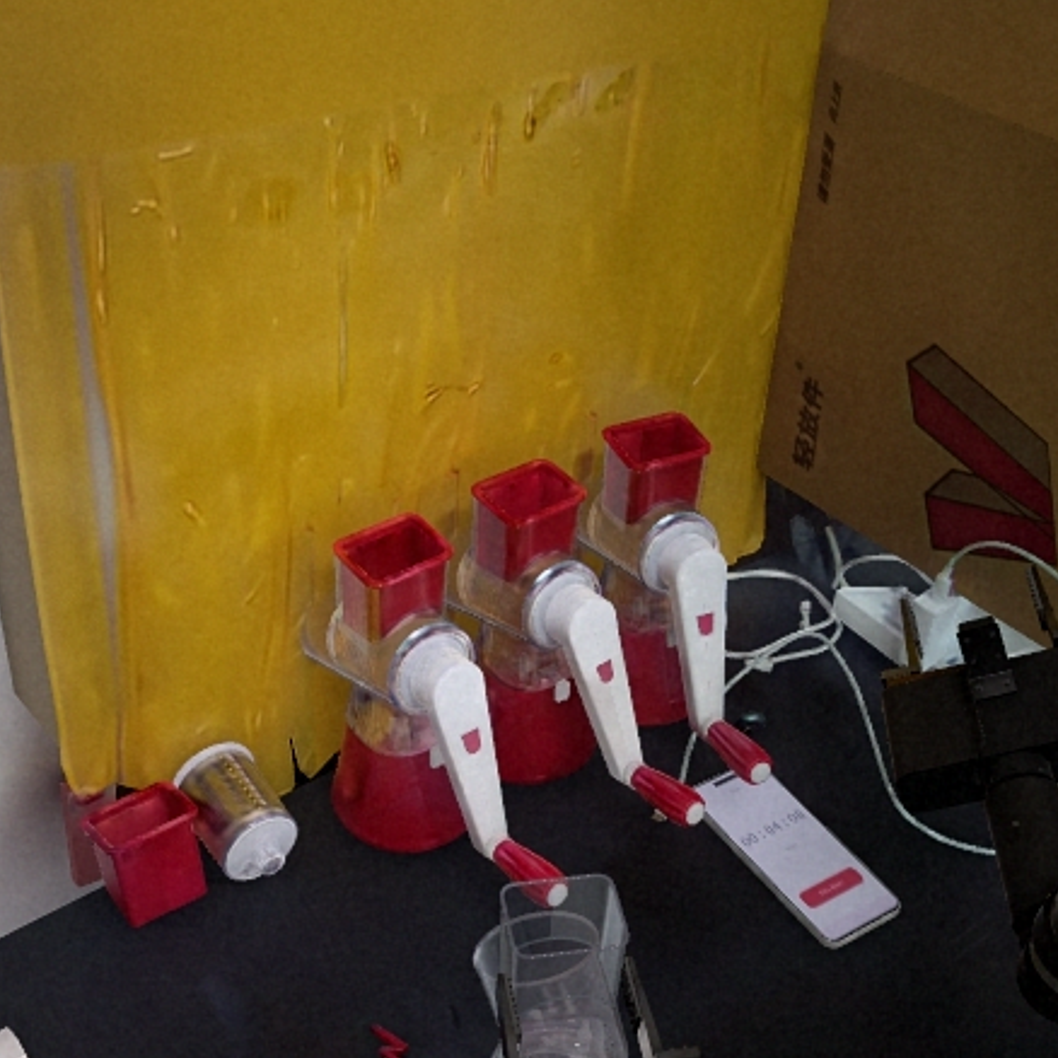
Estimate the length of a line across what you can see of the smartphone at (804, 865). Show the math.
True size: about 16.8 cm
Edge pixels: (715, 776), (869, 930)
Size in pixels = sqrt((869 - 715)^2 + (930 - 776)^2) = 218 px
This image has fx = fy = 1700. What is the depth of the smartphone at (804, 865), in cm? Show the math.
Distance = focal length * true size / size in pixels = 1700 * 16.8 / 218 = 131.0 cm
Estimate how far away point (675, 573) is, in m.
1.237
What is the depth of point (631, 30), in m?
1.121
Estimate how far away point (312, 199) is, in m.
1.035
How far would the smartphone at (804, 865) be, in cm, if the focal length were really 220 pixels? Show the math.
Distance = focal length * true size / size in pixels = 220 * 16.8 / 218 = 17.0 cm
